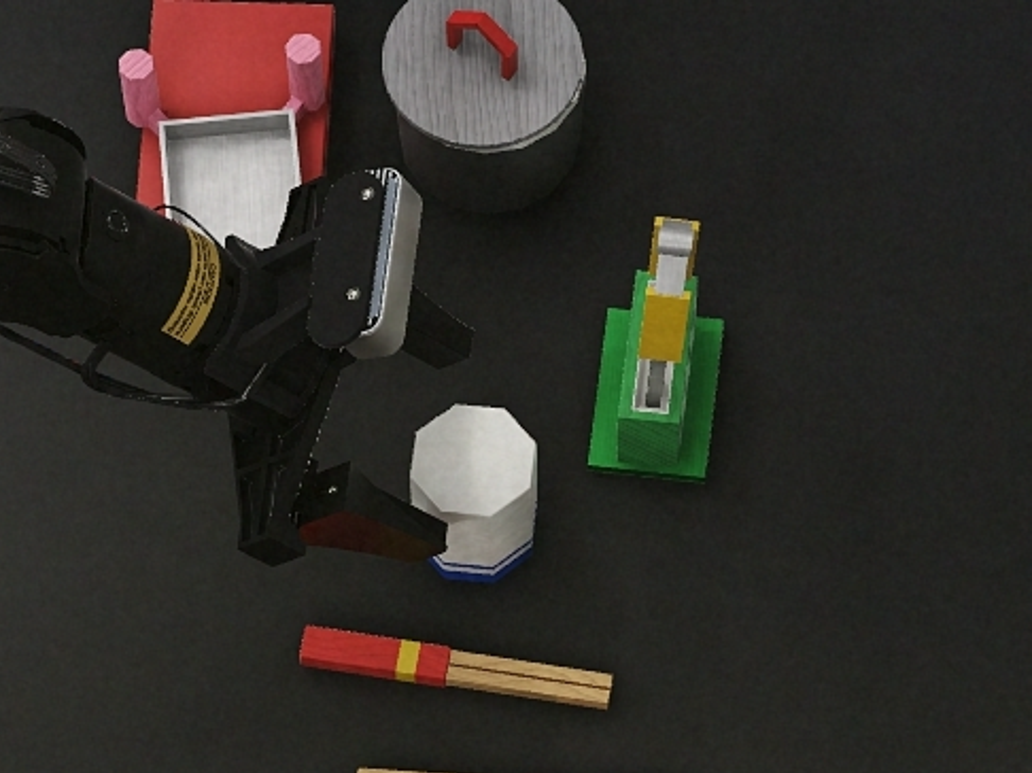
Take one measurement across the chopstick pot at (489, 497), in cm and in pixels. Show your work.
Physical size ≈ 5.2 cm
Edges: (411, 492), (537, 492)
Size in the image = 537 − 411 = 126 px
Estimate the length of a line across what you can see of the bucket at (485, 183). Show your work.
Physical size ≈ 7.7 cm
Edges: (412, 172), (581, 128)
Size in the image = √((581 − 412)² + (172 − 128)²) = 175 px
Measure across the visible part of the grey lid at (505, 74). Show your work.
Physical size ≈ 8.5 cm
Edges: (382, 74), (581, 74)
Size in the image = 581 − 382 = 199 px
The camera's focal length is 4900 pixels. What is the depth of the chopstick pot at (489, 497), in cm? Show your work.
Depth = focal length × physical size ÷ size in the image = 4900 × 5.2 ÷ 126 = 202.2 cm
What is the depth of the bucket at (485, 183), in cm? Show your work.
Depth = focal length × physical size ÷ size in the image = 4900 × 7.7 ÷ 175 = 215.6 cm
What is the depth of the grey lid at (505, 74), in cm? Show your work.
Depth = focal length × physical size ÷ size in the image = 4900 × 8.5 ÷ 199 = 209.3 cm
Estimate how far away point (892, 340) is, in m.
2.106
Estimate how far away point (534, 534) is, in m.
2.069
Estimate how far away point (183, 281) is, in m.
1.891
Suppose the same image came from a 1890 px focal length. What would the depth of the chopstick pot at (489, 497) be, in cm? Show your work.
Depth = focal length × physical size ÷ size in the image = 1890 × 5.2 ÷ 126 = 78.0 cm
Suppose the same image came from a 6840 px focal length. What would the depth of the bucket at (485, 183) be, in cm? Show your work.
Depth = focal length × physical size ÷ size in the image = 6840 × 7.7 ÷ 175 = 301.0 cm
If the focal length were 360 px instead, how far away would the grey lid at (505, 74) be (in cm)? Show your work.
Depth = focal length × physical size ÷ size in the image = 360 × 8.5 ÷ 199 = 15.4 cm
